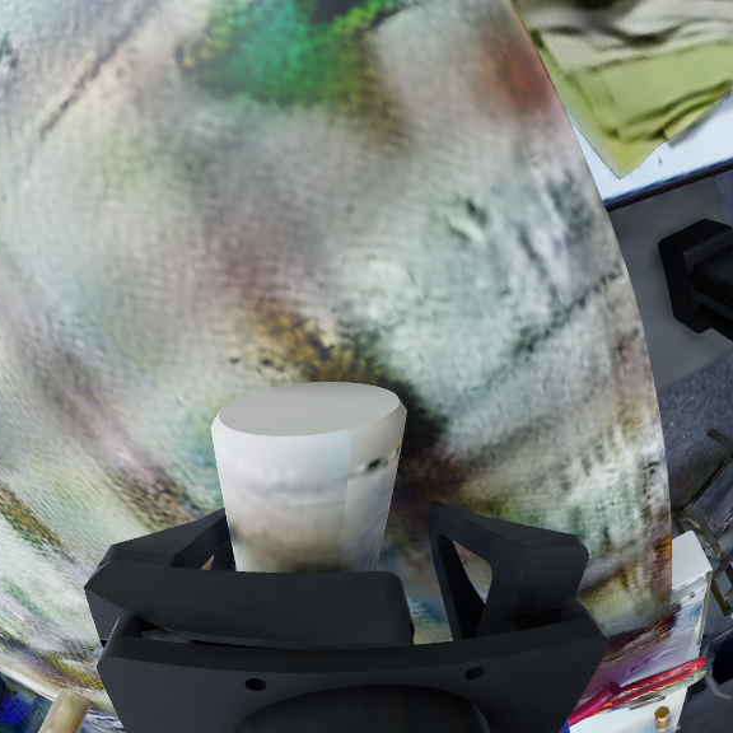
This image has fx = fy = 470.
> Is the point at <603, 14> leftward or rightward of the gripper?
right
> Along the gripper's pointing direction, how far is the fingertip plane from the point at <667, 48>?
14.9 centimetres
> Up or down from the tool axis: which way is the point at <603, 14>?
up
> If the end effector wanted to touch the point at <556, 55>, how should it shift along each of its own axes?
right 19.4 centimetres, up 27.9 centimetres, forward 18.3 centimetres
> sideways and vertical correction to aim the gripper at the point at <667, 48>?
right 29.7 centimetres, up 30.3 centimetres
